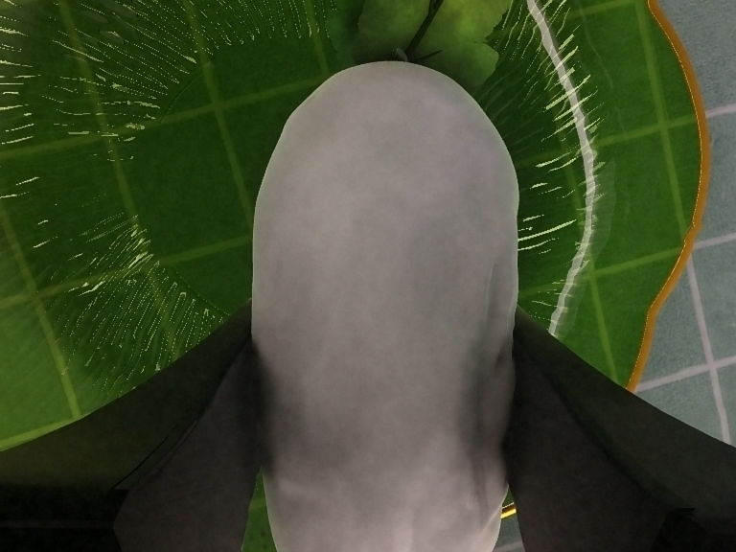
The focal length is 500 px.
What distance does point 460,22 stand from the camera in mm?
111

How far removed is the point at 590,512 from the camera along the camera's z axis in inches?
2.58

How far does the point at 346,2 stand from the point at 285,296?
80 millimetres

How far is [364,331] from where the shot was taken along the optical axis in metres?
0.084

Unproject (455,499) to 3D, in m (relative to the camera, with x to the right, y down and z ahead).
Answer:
(0.016, 0.040, 0.091)

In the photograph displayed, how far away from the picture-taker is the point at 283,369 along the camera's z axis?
90 millimetres

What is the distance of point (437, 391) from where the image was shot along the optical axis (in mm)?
85

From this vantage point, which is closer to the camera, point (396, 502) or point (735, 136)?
point (396, 502)

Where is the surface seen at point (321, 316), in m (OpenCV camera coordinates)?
(-0.008, 0.007, 0.085)

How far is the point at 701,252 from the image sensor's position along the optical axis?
0.637ft

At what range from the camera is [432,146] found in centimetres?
8.7

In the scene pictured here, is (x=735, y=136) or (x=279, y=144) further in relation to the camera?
(x=735, y=136)

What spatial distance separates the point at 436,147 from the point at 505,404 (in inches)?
1.95

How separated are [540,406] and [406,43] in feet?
0.260

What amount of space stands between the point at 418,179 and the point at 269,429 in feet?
0.172

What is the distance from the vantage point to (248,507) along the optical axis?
98 millimetres

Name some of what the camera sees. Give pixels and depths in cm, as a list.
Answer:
- white radish (413,320): 8.4 cm
